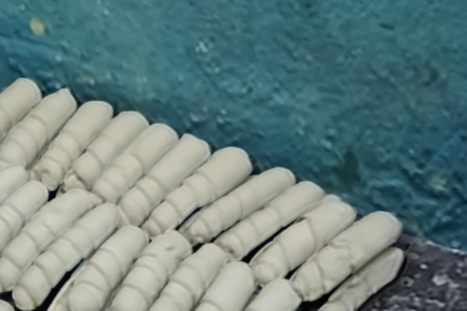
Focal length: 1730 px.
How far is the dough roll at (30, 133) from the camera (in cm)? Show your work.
Real span ≈ 2.3 cm
Edge pixels: (18, 123), (44, 145)
Span in pixels = √((44 − 18)² + (145 − 123)²) = 34 px
Distance = focal length × real span / span in pixels = 1730 × 2.3 / 34 = 117.0 cm
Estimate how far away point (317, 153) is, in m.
1.13
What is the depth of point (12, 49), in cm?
120.1
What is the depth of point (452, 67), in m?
1.03
